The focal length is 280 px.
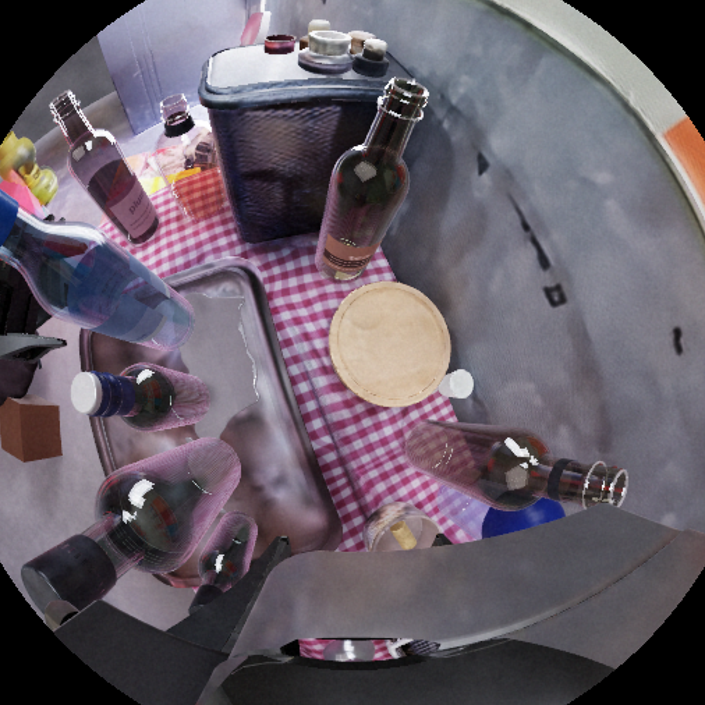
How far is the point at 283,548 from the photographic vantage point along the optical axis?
3.56 inches

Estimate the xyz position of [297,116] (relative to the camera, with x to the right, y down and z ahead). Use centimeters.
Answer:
(-4.8, -20.4, 18.1)

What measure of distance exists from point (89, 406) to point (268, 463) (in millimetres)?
234

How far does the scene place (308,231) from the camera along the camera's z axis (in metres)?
0.39

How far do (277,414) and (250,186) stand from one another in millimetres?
265

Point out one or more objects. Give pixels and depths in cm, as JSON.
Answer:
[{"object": "clear bottle", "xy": [124, 301], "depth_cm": 16.6}, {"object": "small bottle", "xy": [226, 551], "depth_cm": 19.5}]

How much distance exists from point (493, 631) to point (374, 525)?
0.36 meters

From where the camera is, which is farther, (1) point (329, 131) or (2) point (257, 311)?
(2) point (257, 311)

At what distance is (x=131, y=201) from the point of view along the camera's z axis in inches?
9.73

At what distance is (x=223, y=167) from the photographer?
0.733 feet

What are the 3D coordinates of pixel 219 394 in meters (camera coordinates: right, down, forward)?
(-0.163, 0.052, 0.318)

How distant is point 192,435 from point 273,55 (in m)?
0.43

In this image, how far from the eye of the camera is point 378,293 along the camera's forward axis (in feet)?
1.13

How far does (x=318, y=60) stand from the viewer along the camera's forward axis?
0.14 m

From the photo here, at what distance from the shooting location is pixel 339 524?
1.041 ft

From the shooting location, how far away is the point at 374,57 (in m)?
0.14

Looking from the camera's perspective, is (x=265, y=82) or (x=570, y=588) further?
(x=265, y=82)

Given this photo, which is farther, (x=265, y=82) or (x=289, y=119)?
(x=289, y=119)
